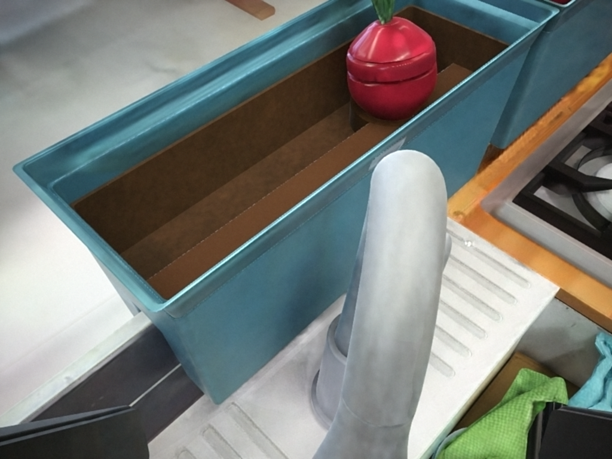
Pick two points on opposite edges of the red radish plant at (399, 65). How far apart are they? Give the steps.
Actual size ≈ 5.0 cm
Endpoints: (351, 43), (436, 83)
Size in pixels = sqrt((436 - 351)^2 + (83 - 43)^2) = 94 px
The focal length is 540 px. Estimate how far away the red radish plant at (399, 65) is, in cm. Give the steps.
Depth = focal length * actual size / size in pixels = 540 * 5.0 / 94 = 28.7 cm
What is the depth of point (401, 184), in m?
0.14
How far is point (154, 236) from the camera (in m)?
0.27
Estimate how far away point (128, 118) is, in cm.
24.4
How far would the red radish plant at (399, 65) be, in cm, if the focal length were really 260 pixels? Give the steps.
Depth = focal length * actual size / size in pixels = 260 * 5.0 / 94 = 13.8 cm
